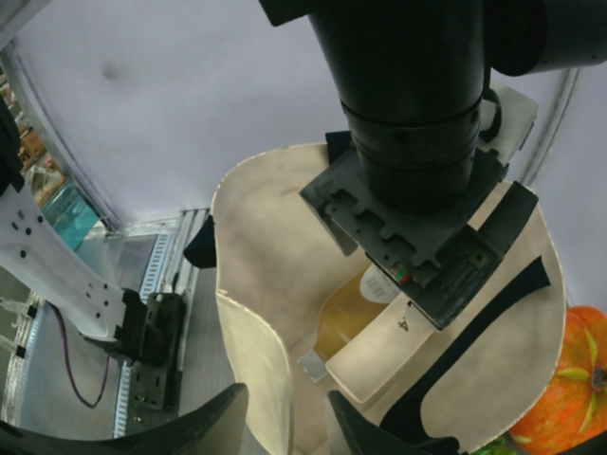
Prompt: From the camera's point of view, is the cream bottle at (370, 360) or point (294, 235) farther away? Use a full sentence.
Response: Out of point (294, 235) and the cream bottle at (370, 360), the one further from the camera is point (294, 235).

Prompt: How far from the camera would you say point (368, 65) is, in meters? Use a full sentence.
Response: Point (368, 65) lies at roughly 0.062 meters from the camera.

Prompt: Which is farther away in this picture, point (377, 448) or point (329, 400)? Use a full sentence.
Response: Looking at point (377, 448) and point (329, 400), the one further back is point (329, 400).

